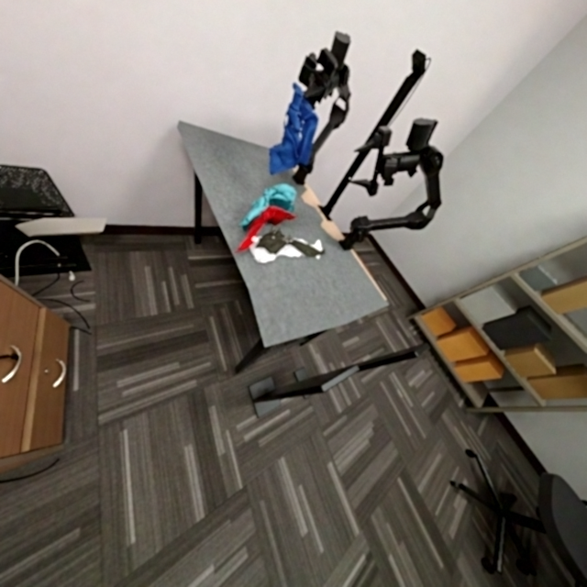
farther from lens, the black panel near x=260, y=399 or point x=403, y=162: the black panel near x=260, y=399
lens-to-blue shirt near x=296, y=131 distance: 638 millimetres
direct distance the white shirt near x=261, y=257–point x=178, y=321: 844 millimetres
